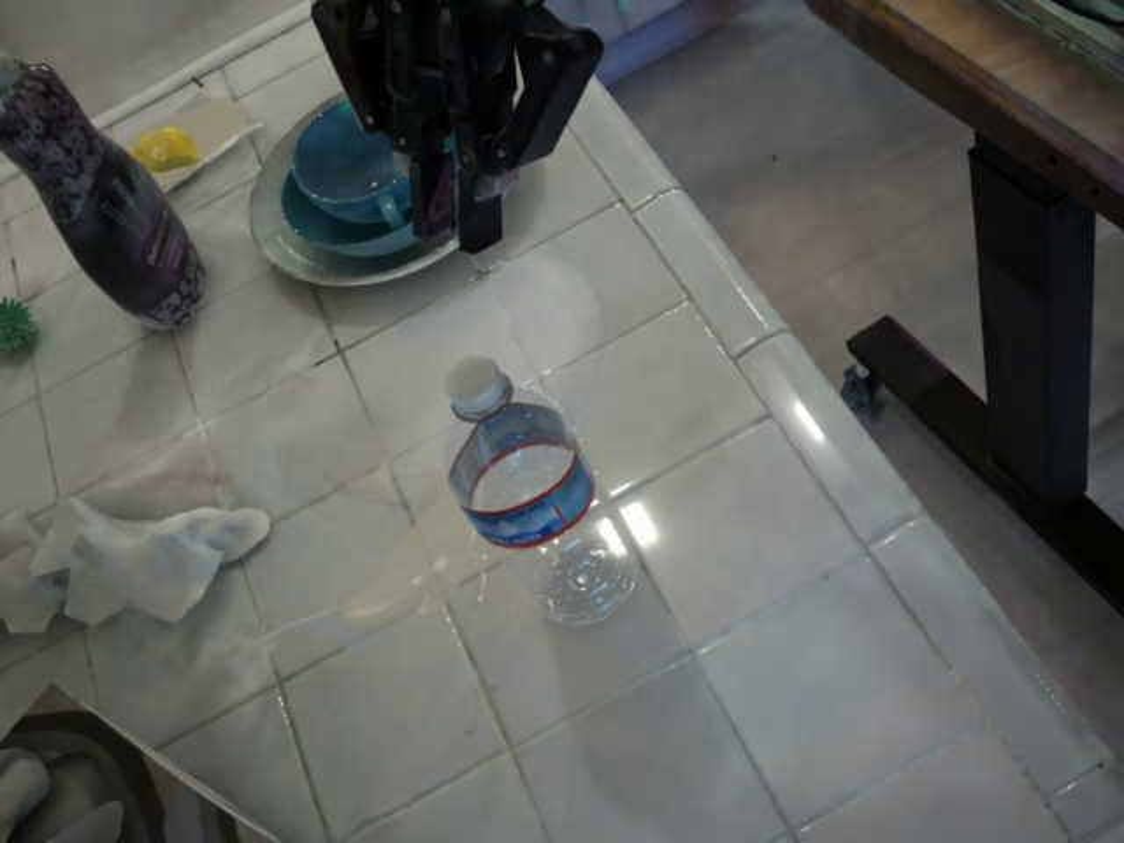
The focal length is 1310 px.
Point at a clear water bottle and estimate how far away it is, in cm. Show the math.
Position in the image: (568, 517)
Endpoints: (486, 541), (591, 469)
Size in pixels = √((591 - 486)² + (541 - 469)²) = 127 px
True size ≈ 6.5 cm
Distance = focal length × true size / size in pixels = 1310 × 6.5 / 127 = 67.0 cm
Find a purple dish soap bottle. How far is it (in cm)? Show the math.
Position in the image: (58, 153)
Endpoints: (18, 77), (184, 322)
Size in pixels = √((184 - 18)² + (322 - 77)²) = 296 px
True size ≈ 21.3 cm
Distance = focal length × true size / size in pixels = 1310 × 21.3 / 296 = 94.3 cm
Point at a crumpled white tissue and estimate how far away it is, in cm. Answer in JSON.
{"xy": [71, 564], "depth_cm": 82.3}
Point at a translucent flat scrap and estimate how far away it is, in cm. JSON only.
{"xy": [422, 608], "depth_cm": 77.6}
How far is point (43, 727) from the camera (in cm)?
65.1
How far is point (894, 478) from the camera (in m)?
0.74
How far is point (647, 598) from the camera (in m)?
0.74
